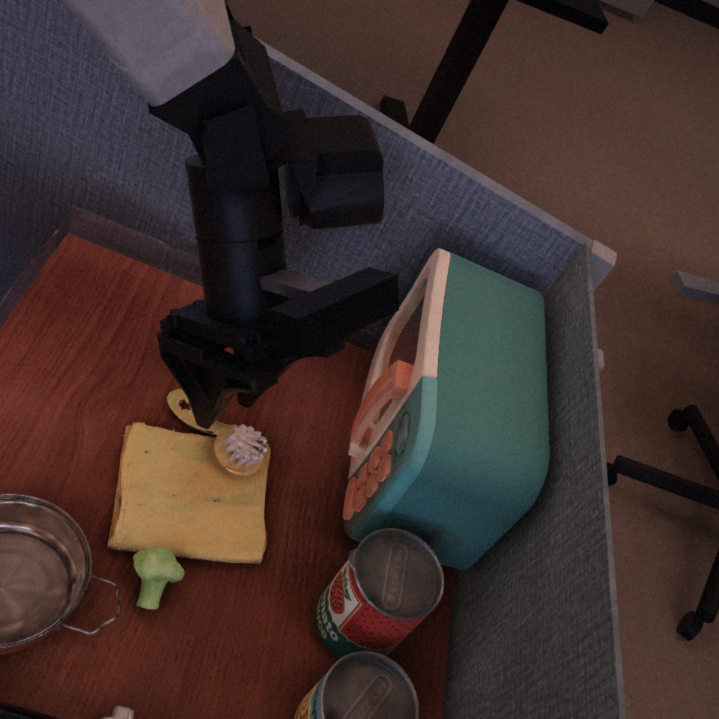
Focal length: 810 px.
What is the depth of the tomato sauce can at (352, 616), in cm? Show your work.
True size: about 6.5 cm
Opposite edges: (321, 594), (396, 646)
Size in the image = sqrt((396 - 321)^2 + (646 - 594)^2) = 91 px
Distance from the camera = focal length * true size / size in the image = 810 * 6.5 / 91 = 57.9 cm
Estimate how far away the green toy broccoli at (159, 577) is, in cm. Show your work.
True size: about 3.3 cm
Opposite edges: (157, 546), (161, 597)
Size in the image = sqrt((161 - 157)^2 + (597 - 546)^2) = 51 px
Distance from the camera = focal length * true size / size in the image = 810 * 3.3 / 51 = 52.4 cm
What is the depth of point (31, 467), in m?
0.56
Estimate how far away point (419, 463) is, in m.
0.54
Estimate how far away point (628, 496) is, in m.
1.88
